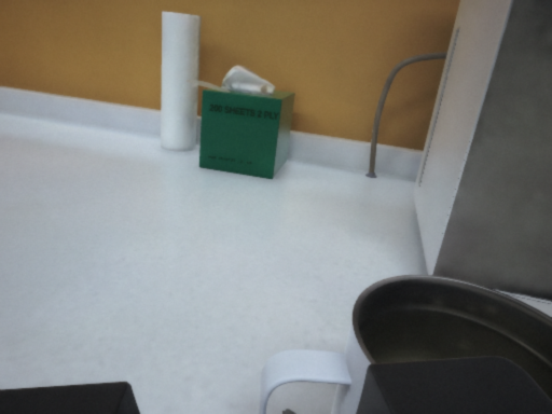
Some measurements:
[request] Let me know the depth of the green tissue box seen at (252, 130). Give it in centimeters.
[reply] 56.3
[request] Let me know the depth of the white paper towel roll seen at (182, 102). Give it in centimeters.
[reply] 64.2
[request] Let me know the depth of pixel (350, 42). Give it in centimeters.
[reply] 62.5
[request] Let me know the depth of pixel (428, 149). Give it in centimeters.
[reply] 46.9
[request] Let me know the depth of pixel (463, 133). Give it in centimeters.
[reply] 30.7
[request] Let me know the depth of pixel (167, 232). Give it in centimeters.
[reply] 39.0
